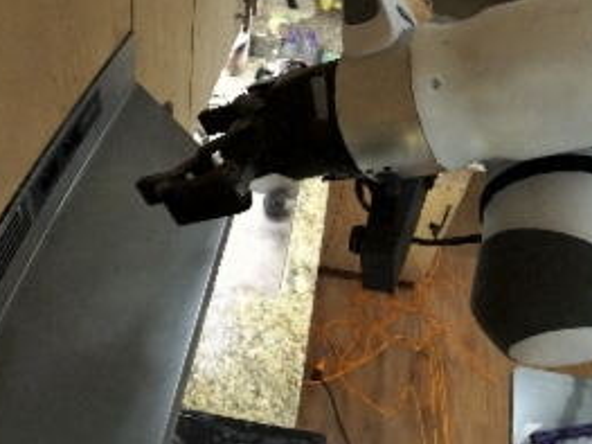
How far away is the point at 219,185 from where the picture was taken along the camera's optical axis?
0.342m

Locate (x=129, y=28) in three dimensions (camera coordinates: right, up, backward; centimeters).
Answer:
(-17.7, 20.2, -57.3)

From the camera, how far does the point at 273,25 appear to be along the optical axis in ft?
6.910

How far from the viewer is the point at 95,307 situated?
455 mm

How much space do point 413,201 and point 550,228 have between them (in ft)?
0.368

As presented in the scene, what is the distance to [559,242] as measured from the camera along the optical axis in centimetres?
28.0

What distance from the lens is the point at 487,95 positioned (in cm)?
27.1

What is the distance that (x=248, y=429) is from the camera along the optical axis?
1.230 m

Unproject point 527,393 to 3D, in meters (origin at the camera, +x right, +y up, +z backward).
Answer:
(0.467, -0.355, -1.088)

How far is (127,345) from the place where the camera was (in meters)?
0.452

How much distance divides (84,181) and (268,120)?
24.5 centimetres

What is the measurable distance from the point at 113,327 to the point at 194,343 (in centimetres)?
7.4

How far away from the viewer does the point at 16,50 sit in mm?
355

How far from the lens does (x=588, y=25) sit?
242 millimetres

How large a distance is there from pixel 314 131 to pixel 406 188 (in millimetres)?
80

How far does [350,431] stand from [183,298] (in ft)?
6.140

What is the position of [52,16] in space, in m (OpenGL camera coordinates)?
(-0.185, 0.152, -0.394)
